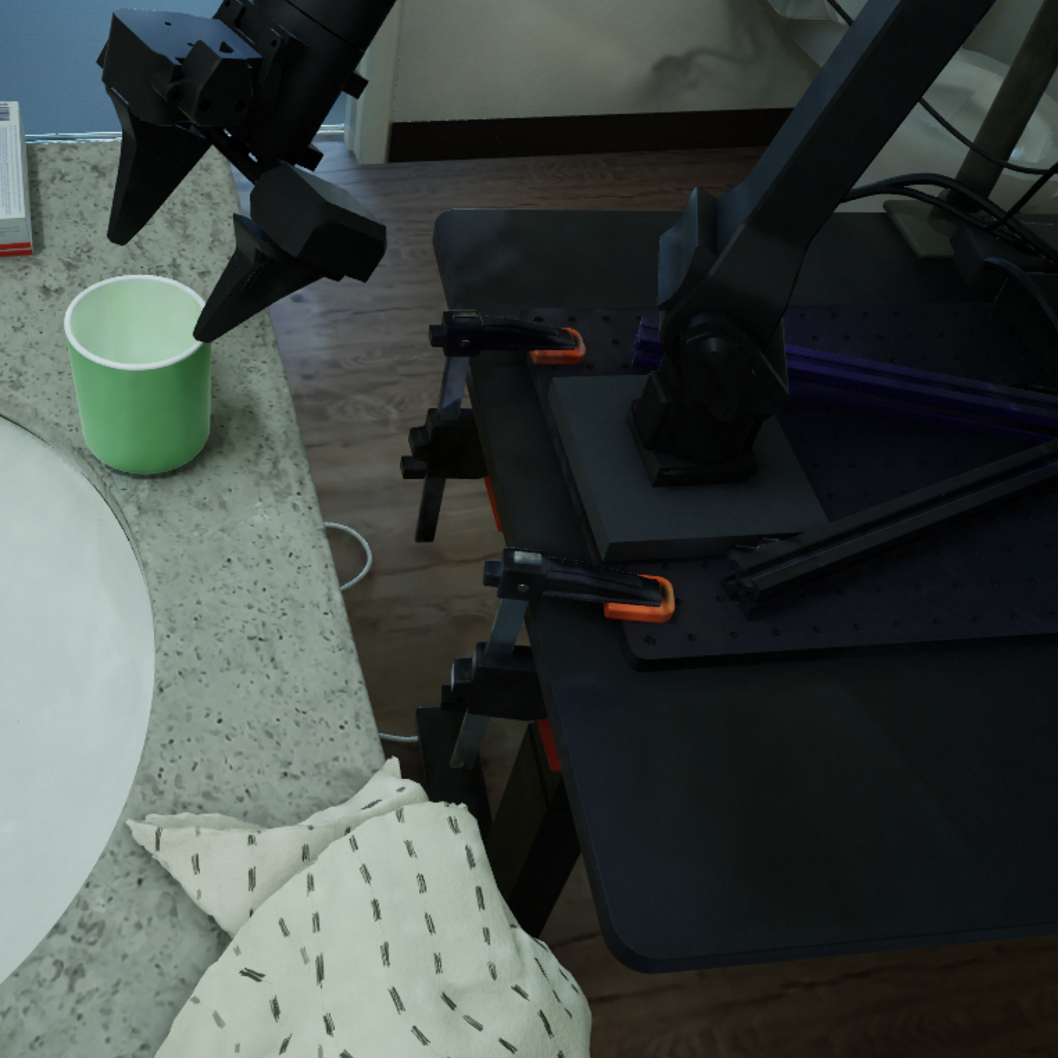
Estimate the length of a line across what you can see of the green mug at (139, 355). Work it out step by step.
Real span ≈ 10.9 cm
Edges: (129, 275), (156, 473)
Apparent span = √((156 - 129)² + (473 - 275)²) = 200 px
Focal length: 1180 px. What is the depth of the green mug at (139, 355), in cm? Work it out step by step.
Distance = focal length × real span / apparent span = 1180 × 10.9 / 200 = 64.3 cm
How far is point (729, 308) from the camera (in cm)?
61.3
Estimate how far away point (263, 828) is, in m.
0.526
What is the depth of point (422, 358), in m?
2.045
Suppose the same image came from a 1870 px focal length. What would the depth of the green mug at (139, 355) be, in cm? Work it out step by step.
Distance = focal length × real span / apparent span = 1870 × 10.9 / 200 = 101.9 cm
